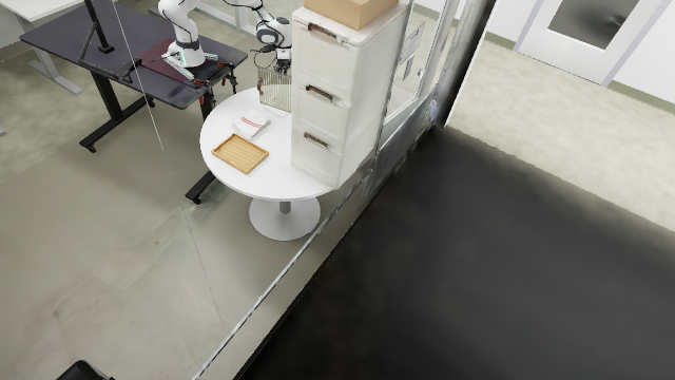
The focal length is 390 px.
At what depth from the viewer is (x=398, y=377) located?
85.80 inches

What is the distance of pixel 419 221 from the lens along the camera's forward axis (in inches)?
112.46

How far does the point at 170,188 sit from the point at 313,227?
1.072 meters

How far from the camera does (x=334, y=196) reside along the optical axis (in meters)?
2.918

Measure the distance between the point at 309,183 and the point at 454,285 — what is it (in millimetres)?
1240

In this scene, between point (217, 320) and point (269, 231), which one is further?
point (269, 231)

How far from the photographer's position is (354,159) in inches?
79.35

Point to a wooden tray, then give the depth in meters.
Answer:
(235, 151), 2.093 meters

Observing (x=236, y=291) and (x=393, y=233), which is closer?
(x=236, y=291)

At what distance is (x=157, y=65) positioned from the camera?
7.435 ft

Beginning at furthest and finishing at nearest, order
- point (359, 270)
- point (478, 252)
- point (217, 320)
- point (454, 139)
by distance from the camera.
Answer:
point (454, 139) > point (478, 252) > point (359, 270) > point (217, 320)

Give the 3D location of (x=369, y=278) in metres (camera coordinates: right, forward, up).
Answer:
(0.207, 2.537, -0.567)

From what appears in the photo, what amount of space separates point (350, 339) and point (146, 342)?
1134mm

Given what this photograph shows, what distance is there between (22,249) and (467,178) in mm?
3107

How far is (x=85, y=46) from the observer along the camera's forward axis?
2.031 meters

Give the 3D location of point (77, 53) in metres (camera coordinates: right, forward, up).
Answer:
(-1.508, 2.286, 0.792)

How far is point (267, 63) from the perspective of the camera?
3.858m

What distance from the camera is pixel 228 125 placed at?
2224 mm
